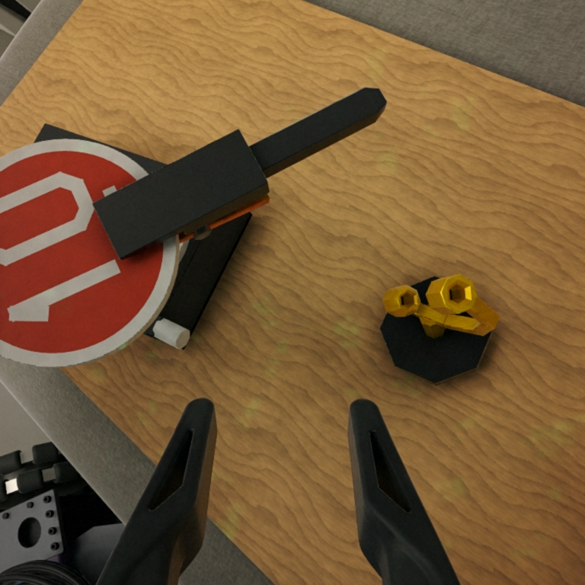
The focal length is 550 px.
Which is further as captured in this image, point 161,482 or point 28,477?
point 28,477

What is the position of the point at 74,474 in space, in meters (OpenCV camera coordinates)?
(-0.234, 0.195, 0.589)

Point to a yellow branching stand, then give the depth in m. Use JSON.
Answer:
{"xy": [457, 329], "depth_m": 0.218}

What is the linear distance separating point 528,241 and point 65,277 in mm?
204

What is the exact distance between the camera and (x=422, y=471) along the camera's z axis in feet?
0.793

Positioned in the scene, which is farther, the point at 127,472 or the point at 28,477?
the point at 28,477

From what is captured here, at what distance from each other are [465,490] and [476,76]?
20.7 centimetres

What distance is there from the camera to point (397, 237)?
0.277 m

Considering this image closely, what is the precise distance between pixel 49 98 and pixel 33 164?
0.925 feet

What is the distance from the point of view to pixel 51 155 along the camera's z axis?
149 mm

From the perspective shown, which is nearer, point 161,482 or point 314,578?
point 161,482

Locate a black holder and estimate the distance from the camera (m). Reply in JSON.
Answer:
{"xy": [231, 187], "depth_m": 0.144}

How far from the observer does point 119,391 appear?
30.2 centimetres

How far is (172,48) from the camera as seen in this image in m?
0.367

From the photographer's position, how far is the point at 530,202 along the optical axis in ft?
0.856

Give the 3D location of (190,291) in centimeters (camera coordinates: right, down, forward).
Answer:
(-5.2, -0.1, 28.2)

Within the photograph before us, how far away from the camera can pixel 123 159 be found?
15.0 cm

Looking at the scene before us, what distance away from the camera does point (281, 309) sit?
0.286 metres

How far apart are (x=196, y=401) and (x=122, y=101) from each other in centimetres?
31.5
